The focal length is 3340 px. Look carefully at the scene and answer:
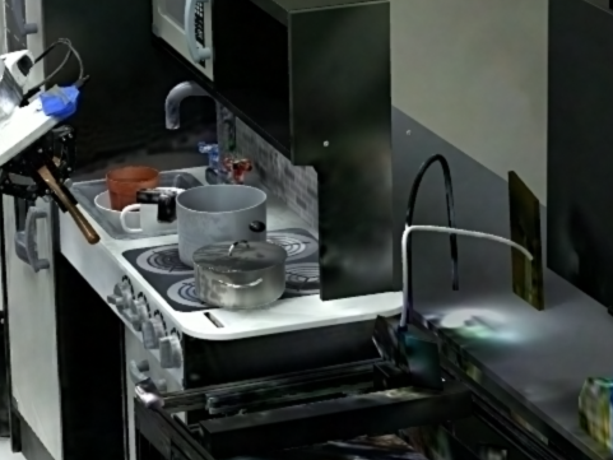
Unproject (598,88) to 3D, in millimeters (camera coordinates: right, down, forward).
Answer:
(369, -179, 4226)

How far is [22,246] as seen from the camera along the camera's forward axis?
4833 mm

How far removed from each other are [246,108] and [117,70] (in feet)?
1.28

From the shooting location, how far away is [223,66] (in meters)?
4.39

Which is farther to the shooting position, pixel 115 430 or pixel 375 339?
pixel 115 430

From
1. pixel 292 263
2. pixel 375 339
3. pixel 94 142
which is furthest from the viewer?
pixel 94 142

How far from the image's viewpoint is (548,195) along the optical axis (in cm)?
440.7

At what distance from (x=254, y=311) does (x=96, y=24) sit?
2.087 ft

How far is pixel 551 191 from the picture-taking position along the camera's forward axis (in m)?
4.40

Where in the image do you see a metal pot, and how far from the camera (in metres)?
(218,286), 4.167 metres

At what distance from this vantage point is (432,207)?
4696mm

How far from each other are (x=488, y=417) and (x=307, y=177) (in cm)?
62.0

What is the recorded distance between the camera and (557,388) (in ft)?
13.23

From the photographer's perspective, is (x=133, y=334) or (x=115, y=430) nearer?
(x=133, y=334)

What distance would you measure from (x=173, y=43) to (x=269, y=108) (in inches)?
11.76

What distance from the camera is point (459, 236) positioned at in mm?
4574

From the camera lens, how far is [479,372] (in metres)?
4.16

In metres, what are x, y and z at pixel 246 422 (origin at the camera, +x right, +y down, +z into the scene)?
(-0.070, 0.224, 3.880)
